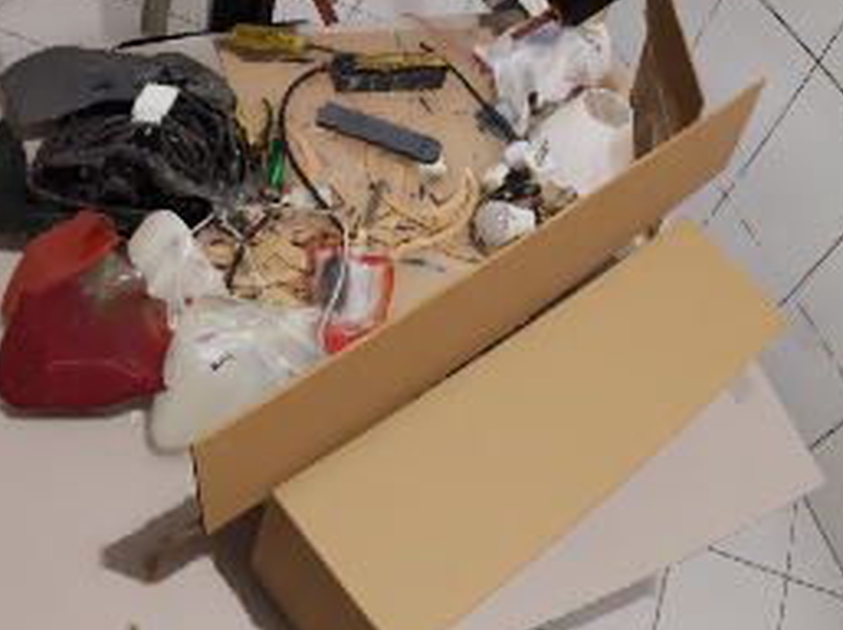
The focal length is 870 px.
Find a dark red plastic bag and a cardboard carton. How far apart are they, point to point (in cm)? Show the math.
Dark red plastic bag: at (77, 369), depth: about 82.2 cm
Cardboard carton: at (677, 316), depth: about 81.6 cm
Difference across the image: about 59.8 cm
Depth difference = 82.2 - 81.6 = 0.6 cm
Distance = sqrt(difference across the image^2 + depth difference^2) = sqrt(59.8^2 + 0.6^2) = 59.8 cm
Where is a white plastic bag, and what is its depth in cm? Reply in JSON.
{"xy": [280, 346], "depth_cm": 90.0}
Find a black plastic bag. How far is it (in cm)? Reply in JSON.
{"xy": [63, 70], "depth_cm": 111.2}
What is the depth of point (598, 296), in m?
0.814
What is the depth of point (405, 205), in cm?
112.6
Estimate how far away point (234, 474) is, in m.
0.589
